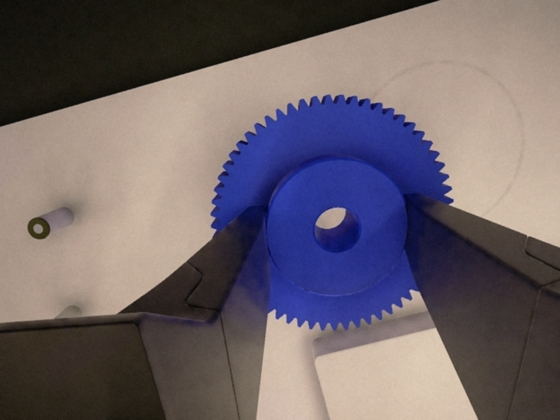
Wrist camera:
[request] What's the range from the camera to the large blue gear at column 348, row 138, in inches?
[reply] ~4.3 in
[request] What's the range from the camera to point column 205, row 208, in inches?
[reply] ~6.5 in
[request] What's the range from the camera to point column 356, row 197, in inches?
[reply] ~4.0 in
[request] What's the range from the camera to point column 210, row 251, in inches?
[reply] ~3.1 in
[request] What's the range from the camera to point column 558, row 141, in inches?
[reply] ~6.3 in
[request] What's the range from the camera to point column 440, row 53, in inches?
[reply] ~6.1 in
